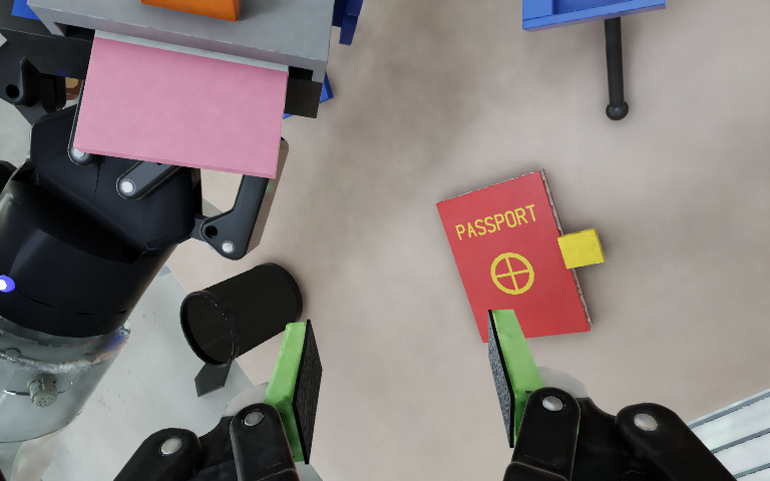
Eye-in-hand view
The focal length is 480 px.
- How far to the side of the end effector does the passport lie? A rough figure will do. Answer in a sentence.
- To line the gripper up with the passport, it needs to move 0.10 meters to the right.
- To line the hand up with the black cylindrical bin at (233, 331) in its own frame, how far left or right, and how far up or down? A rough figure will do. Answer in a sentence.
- Aligning the claw with the black cylindrical bin at (233, 331) in the gripper frame takes 0.15 meters to the left and 0.17 meters down.
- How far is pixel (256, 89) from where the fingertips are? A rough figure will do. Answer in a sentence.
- Pixel (256, 89) lies roughly 0.09 meters from the fingertips.
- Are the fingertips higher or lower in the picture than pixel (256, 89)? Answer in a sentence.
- In the picture, the fingertips appear lower than pixel (256, 89).
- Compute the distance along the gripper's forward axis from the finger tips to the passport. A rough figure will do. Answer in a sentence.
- Projected onto the approach axis, the distance from the fingertips to the passport comes to 0.19 meters.
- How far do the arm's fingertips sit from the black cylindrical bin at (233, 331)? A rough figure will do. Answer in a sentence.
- The gap between the jaw tips and the black cylindrical bin is about 0.32 meters.
